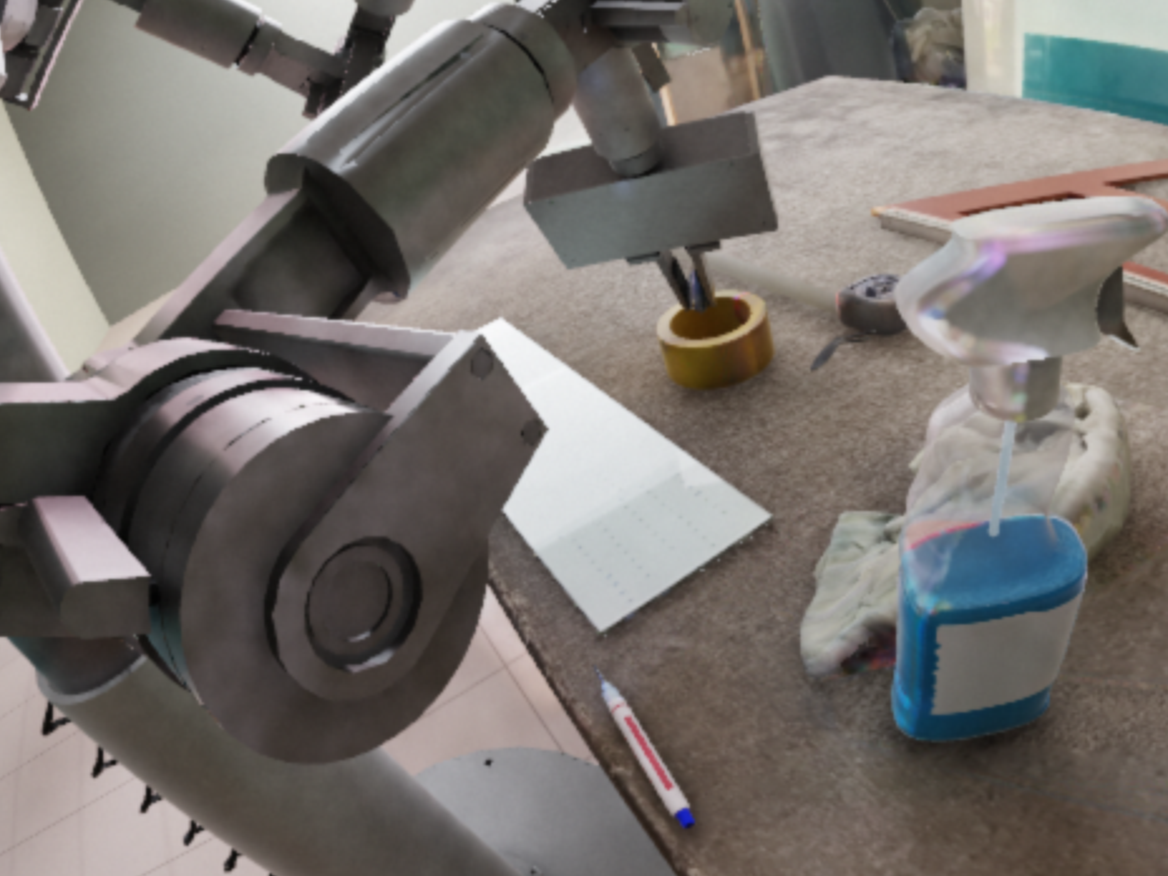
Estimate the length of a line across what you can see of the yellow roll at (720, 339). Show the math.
True size ≈ 9.8 cm
Opposite edges: (665, 357), (770, 324)
Size in the image = √((770 − 665)² + (357 − 324)²) = 110 px
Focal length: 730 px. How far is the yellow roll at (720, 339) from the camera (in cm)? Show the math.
Depth = focal length × true size / size in the image = 730 × 9.8 / 110 = 65.0 cm
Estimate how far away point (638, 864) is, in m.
0.738
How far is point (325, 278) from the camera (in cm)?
22.9
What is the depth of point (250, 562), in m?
0.098
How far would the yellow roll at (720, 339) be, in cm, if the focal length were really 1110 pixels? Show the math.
Depth = focal length × true size / size in the image = 1110 × 9.8 / 110 = 98.9 cm
